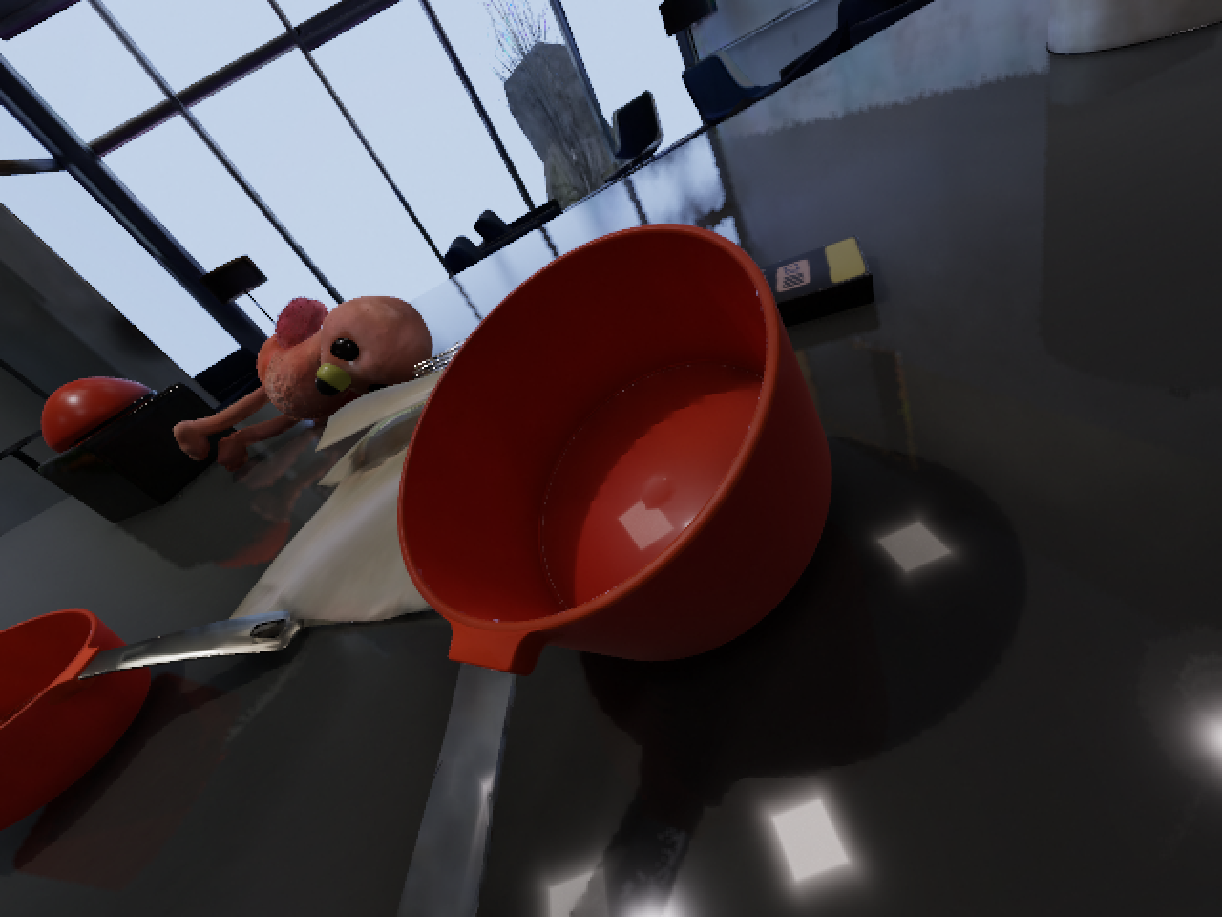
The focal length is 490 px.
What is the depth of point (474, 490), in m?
0.130
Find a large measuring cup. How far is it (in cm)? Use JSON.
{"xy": [625, 405], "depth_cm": 14.9}
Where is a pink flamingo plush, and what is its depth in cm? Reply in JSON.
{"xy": [388, 348], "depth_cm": 35.5}
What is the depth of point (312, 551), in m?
0.221
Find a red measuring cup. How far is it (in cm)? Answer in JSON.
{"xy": [50, 656], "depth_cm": 21.0}
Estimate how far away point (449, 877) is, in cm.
6.8
